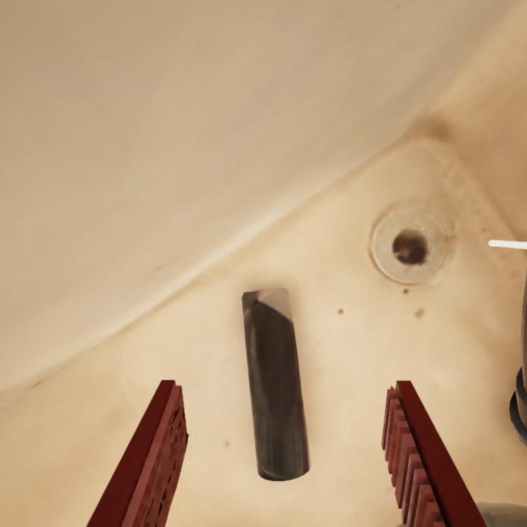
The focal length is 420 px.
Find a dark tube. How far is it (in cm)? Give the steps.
Position in the image: (284, 400)
Edges: (266, 289), (285, 480)
Apparent size = sqrt((285 - 266)^2 + (480 - 289)^2) = 192 px
Real size: about 11.4 cm
Distance = focal length * real size / apparent size = 420 * 11.4 / 192 = 24.9 cm
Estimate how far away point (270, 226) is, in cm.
26.9
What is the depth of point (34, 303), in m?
0.12
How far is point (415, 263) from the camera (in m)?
0.28
